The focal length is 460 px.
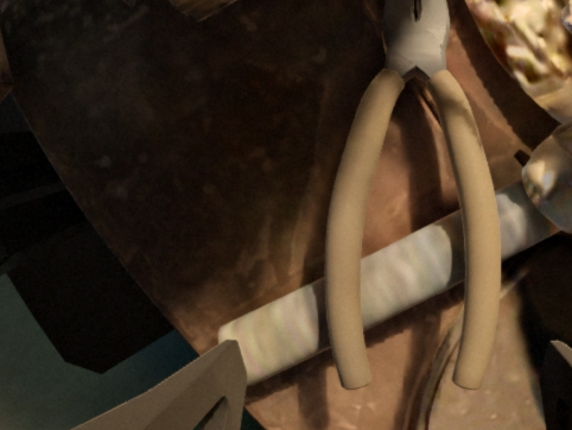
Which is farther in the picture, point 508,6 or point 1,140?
point 1,140

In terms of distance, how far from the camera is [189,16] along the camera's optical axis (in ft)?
0.50

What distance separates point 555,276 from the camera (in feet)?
0.60

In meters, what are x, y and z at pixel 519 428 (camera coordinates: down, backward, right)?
(0.112, -0.197, 0.116)

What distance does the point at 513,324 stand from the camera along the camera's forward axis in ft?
0.61

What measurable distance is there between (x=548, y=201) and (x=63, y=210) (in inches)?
22.45

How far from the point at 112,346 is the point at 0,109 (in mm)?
495

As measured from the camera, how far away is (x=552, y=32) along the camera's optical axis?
14.5 centimetres

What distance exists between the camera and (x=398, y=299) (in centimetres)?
17.2

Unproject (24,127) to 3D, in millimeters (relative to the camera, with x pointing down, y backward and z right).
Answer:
(-161, -765, -500)

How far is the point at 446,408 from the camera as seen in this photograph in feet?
0.64

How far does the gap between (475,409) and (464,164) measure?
0.409 feet

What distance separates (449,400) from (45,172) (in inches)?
24.41

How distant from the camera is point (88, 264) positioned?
802 mm

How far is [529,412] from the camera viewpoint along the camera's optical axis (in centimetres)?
19.5

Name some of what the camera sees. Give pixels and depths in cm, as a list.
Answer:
- beige handled pliers (427, 55): 16.1 cm
